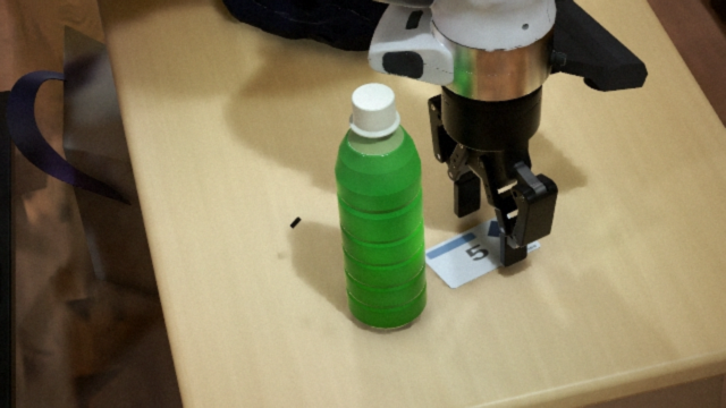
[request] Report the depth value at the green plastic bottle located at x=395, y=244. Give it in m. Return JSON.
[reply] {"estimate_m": 1.23}
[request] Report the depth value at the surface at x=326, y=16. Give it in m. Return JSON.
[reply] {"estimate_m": 1.56}
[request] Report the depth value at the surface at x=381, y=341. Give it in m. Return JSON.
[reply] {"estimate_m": 1.29}
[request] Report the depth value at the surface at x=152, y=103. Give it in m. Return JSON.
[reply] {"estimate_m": 1.52}
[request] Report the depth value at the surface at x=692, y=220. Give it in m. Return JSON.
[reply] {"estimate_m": 1.37}
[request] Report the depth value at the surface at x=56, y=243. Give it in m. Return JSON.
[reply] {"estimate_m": 2.04}
